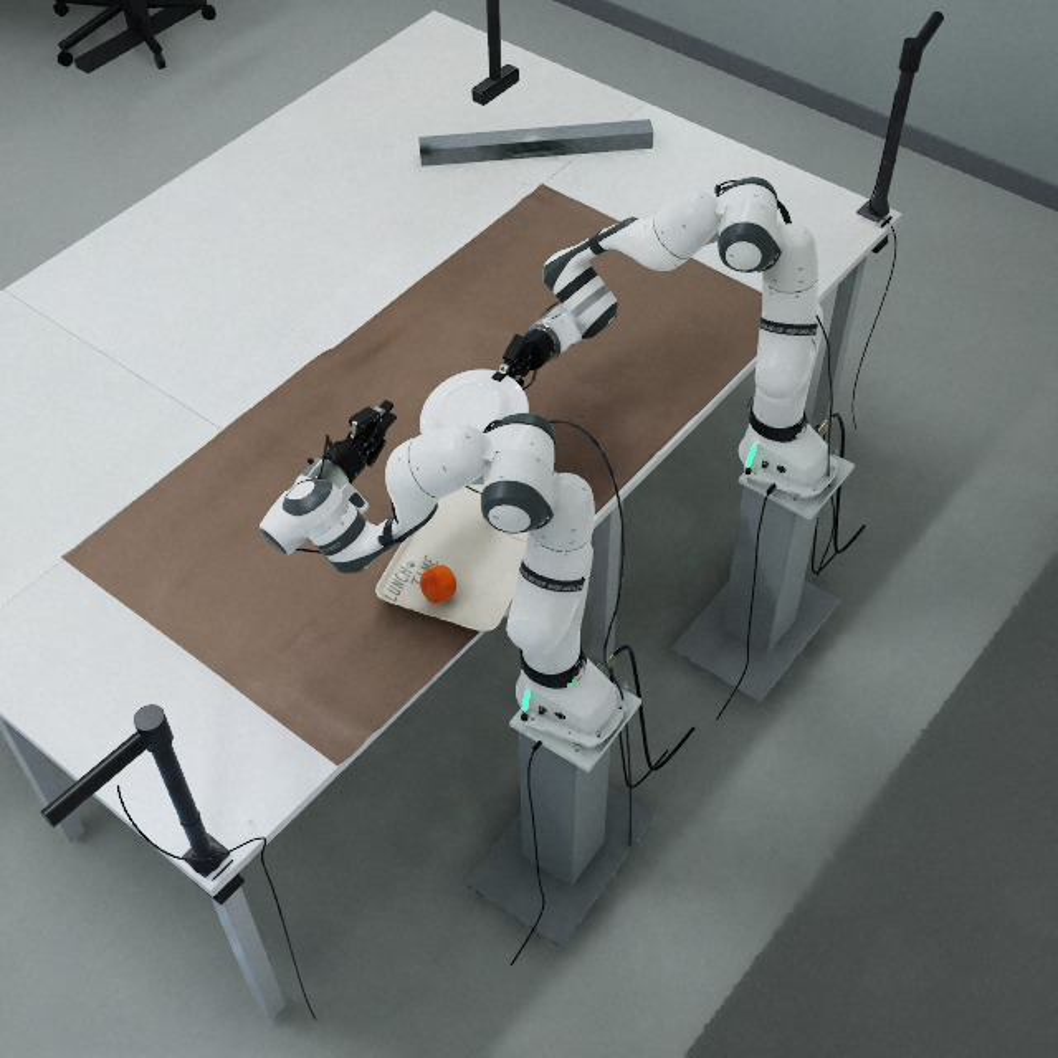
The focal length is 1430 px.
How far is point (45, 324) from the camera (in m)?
3.416
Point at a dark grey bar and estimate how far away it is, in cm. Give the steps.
Pixel: (511, 142)
Endpoints: (420, 151), (654, 133)
Apparent span = √((654 − 420)² + (151 − 133)²) = 235 px
Real span ≈ 62.1 cm
Distance from the camera = focal length × real span / apparent span = 1430 × 62.1 / 235 = 377.9 cm
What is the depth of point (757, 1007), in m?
3.105
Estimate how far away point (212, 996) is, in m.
3.136
